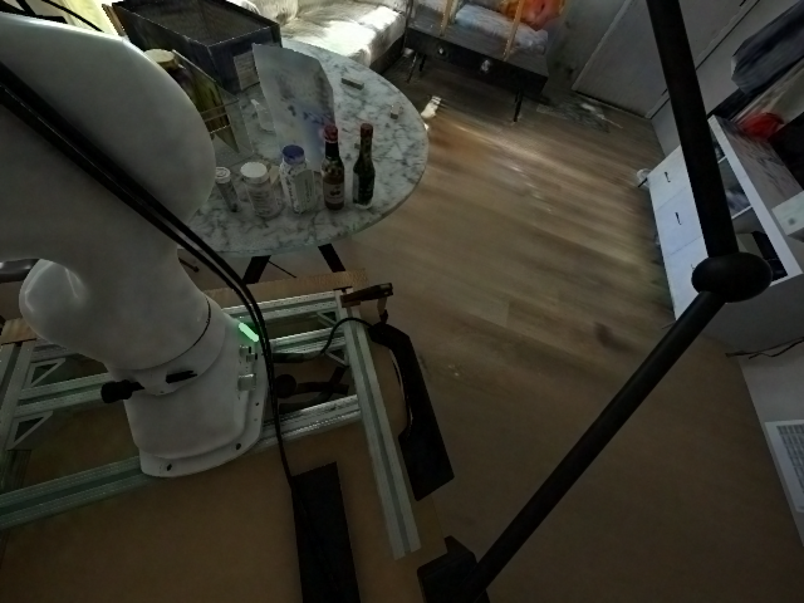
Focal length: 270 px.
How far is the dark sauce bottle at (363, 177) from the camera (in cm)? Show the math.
Real size ≈ 15.3 cm
Edge pixels: (362, 208), (366, 139)
Size in the image = √((366 − 362)² + (208 − 139)²) = 69 px
Depth = focal length × real size / size in the image = 270 × 15.3 / 69 = 59.9 cm
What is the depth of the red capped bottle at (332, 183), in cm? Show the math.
Real size ≈ 14.7 cm
Edge pixels: (331, 143), (333, 210)
Size in the image = √((333 − 331)² + (210 − 143)²) = 67 px
Depth = focal length × real size / size in the image = 270 × 14.7 / 67 = 59.2 cm
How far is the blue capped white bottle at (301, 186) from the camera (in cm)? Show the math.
Real size ≈ 6.6 cm
Edge pixels: (282, 189), (315, 185)
Size in the image = √((315 − 282)² + (189 − 185)²) = 33 px
Depth = focal length × real size / size in the image = 270 × 6.6 / 33 = 54.0 cm
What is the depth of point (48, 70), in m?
0.123
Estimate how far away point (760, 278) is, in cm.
26.3
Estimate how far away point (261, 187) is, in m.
0.529
